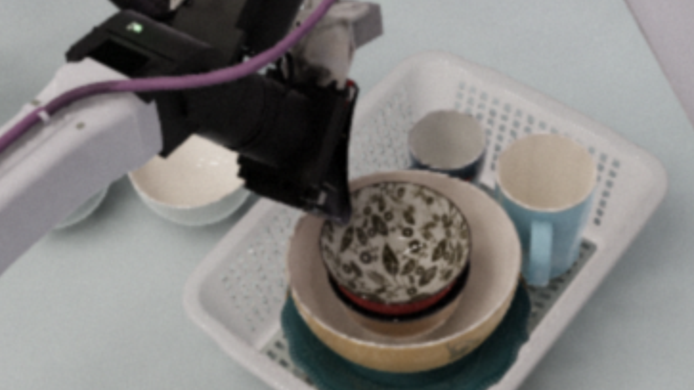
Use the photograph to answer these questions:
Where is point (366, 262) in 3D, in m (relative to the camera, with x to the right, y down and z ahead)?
(0.016, 0.055, 0.937)

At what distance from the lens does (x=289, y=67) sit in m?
0.803

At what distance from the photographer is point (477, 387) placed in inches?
35.35

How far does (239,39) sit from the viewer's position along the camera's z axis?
73.5cm

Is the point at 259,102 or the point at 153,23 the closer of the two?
the point at 153,23

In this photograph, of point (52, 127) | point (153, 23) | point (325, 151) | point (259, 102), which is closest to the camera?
point (52, 127)

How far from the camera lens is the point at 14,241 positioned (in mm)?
626

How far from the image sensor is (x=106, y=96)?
2.163ft

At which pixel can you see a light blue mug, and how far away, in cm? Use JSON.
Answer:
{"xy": [549, 182], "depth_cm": 100.7}

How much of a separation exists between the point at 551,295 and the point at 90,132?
49.5 cm

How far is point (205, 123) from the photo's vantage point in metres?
0.714

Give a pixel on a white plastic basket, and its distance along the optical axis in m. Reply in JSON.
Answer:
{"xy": [650, 186], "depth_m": 0.949}

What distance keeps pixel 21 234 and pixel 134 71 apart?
0.116 metres

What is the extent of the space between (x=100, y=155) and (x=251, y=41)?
149 millimetres

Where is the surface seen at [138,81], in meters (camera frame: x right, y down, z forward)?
(-0.117, -0.064, 0.651)

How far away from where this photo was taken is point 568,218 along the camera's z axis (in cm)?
93.0

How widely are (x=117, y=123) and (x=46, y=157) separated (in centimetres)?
4.8

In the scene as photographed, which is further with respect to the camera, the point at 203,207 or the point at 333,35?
the point at 203,207

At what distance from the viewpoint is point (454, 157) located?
106.3 centimetres
